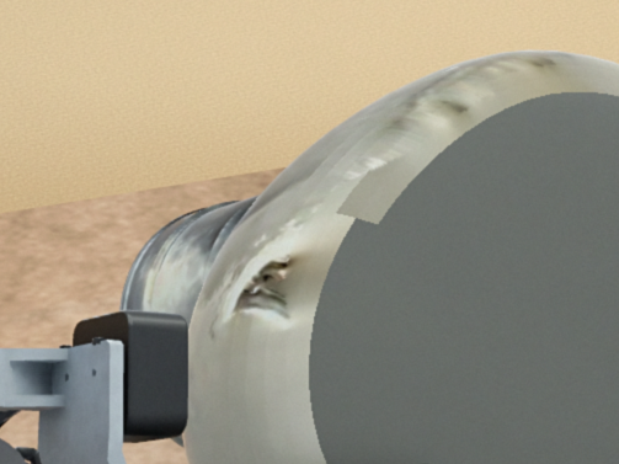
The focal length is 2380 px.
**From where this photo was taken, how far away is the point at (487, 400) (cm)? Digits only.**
85.4

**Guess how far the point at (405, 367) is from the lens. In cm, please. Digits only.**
84.1

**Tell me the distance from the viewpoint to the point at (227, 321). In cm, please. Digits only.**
84.8

